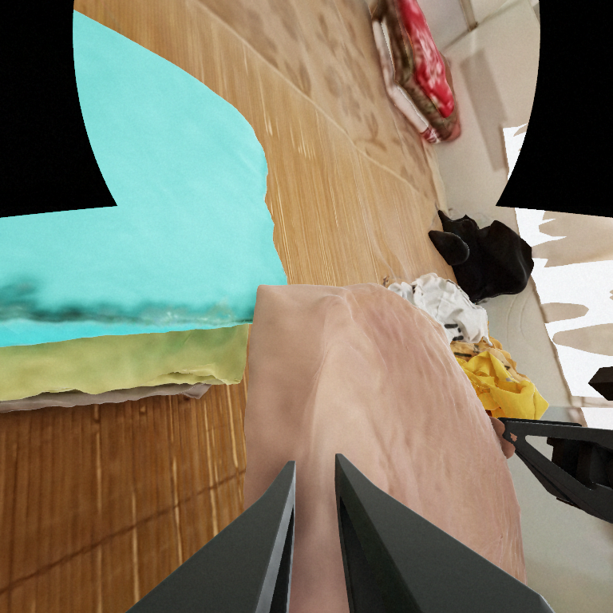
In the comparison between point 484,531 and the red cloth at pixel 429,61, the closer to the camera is point 484,531.
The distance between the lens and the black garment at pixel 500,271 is 1.022 m.
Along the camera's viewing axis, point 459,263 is 1.065 m out.
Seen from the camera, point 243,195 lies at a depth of 0.226 m.
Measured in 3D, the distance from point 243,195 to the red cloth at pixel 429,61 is 1.277 m.
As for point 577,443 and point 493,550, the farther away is point 577,443.
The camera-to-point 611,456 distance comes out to 0.208 m.
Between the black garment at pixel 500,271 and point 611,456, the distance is 0.998 m.
